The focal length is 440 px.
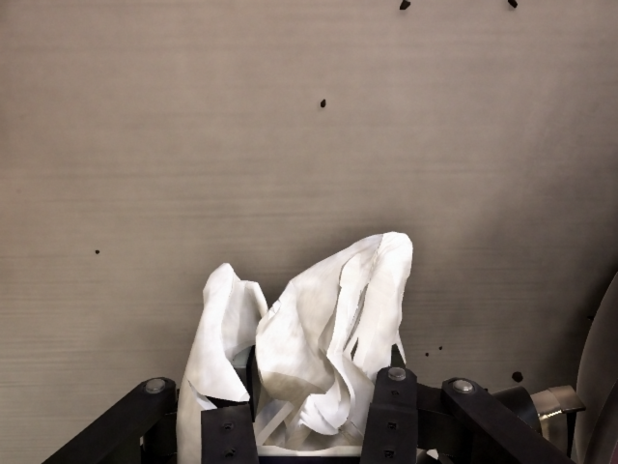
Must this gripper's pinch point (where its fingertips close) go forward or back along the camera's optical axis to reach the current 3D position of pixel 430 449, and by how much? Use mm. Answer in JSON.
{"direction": "back", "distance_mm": 53}

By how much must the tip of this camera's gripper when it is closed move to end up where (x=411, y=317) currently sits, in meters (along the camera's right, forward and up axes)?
(0.043, 0.002, 0.009)

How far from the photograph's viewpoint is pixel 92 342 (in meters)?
0.187

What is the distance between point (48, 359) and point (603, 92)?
234 mm

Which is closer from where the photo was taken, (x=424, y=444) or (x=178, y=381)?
(x=424, y=444)

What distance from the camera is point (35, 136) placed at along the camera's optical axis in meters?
0.147

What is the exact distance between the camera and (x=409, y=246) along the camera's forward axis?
0.144 meters

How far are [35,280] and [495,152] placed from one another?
0.583 ft

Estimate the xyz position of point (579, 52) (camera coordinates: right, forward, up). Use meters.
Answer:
(0.084, 0.138, 0.056)

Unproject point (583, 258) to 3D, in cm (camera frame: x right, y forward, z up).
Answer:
(10.7, 17.3, -1.0)

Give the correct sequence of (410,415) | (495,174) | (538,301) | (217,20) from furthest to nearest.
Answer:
(538,301) → (495,174) → (217,20) → (410,415)

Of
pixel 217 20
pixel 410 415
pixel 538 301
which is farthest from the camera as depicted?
pixel 538 301

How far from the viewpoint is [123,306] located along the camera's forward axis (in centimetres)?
17.9

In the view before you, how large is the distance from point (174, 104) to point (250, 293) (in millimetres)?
67

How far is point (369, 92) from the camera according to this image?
0.467 ft

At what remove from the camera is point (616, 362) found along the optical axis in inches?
5.31

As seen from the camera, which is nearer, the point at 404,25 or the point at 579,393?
the point at 404,25

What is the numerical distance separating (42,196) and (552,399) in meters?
0.190

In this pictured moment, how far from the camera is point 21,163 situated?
0.151 meters

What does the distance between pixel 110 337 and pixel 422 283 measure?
13.1 centimetres

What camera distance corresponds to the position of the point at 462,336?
0.189 metres

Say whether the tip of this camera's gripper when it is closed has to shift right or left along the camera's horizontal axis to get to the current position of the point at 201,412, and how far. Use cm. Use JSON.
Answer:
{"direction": "left", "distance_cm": 2.7}

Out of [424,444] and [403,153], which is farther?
[403,153]

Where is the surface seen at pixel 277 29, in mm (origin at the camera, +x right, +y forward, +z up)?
(-9, 134, 61)

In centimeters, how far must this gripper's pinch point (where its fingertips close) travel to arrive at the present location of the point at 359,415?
5.1

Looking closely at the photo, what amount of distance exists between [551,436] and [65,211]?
185 millimetres

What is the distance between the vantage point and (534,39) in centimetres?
13.6
